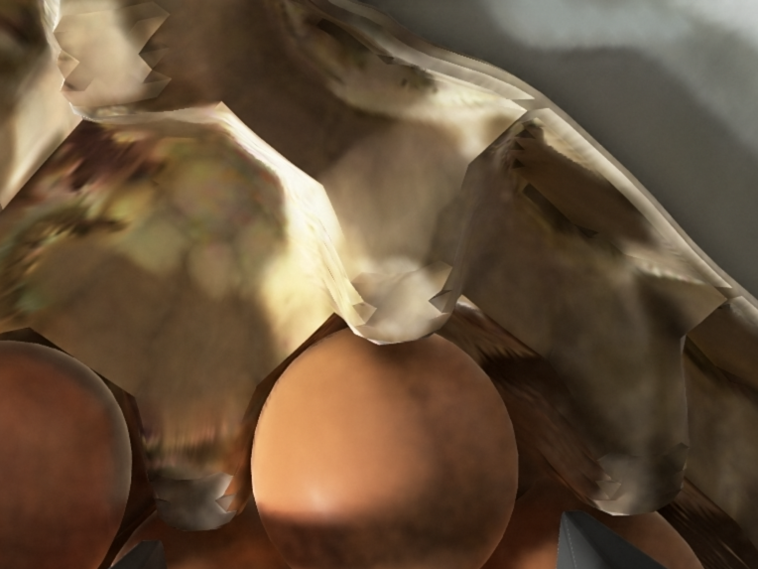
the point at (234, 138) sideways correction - Left: 0.8 in.
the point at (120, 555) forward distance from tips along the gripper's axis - 0.7 in.
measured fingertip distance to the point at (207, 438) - 1.2 in.
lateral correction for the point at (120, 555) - Left.
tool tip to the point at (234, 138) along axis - 1.6 in.
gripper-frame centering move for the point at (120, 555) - Left: 1.6 in and down: 0.6 in.
